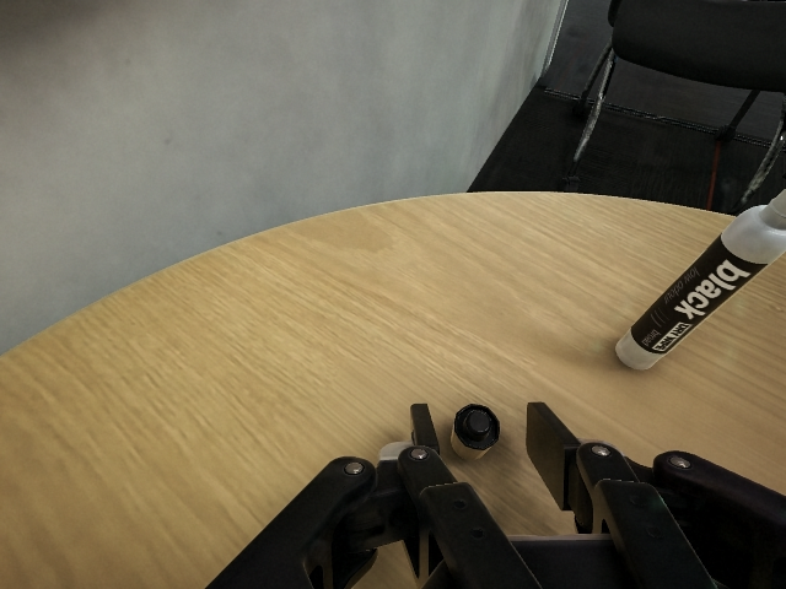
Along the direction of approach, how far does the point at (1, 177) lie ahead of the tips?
2.6 in

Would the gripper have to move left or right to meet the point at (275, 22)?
left

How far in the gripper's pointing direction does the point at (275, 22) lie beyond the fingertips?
8.2 in

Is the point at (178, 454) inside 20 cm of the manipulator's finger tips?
yes

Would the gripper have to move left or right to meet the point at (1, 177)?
left

